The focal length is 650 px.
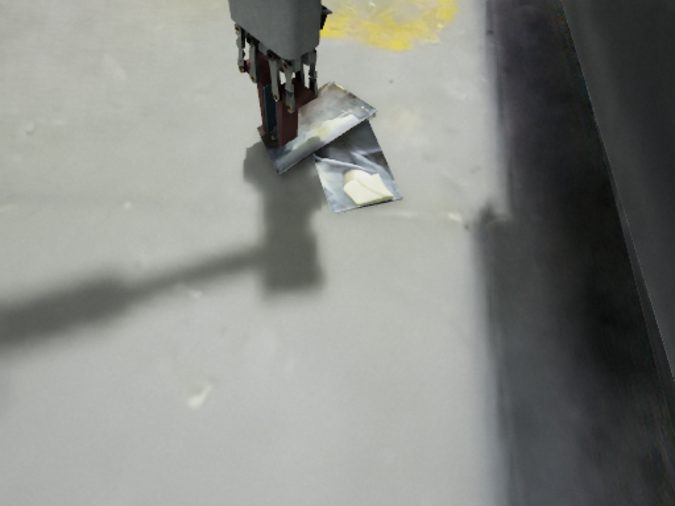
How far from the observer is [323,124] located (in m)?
0.689

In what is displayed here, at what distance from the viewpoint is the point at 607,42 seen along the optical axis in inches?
12.18

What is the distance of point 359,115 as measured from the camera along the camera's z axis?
2.297ft

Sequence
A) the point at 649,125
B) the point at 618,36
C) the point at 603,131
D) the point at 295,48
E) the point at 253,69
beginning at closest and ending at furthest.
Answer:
the point at 649,125, the point at 618,36, the point at 603,131, the point at 295,48, the point at 253,69

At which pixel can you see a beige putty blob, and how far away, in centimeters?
[359, 196], 62.9 centimeters

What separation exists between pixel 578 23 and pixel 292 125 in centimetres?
32.0

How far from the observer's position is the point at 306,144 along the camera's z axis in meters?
0.672

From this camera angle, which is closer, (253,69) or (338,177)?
(253,69)

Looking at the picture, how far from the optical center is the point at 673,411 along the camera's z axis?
0.987 feet

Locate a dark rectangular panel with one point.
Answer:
(334,166)

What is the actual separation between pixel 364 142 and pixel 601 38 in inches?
14.80

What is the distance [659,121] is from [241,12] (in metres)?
0.383

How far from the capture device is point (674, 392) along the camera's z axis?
301mm

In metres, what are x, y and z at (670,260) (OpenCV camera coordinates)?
(0.130, 0.003, 0.252)

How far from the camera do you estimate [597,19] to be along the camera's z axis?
32.2cm

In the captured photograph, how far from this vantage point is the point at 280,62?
0.556 meters

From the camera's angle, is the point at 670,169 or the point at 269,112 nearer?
the point at 670,169

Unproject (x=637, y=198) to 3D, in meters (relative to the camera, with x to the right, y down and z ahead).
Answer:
(0.134, -0.024, 0.288)

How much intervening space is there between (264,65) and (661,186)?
42.8 cm
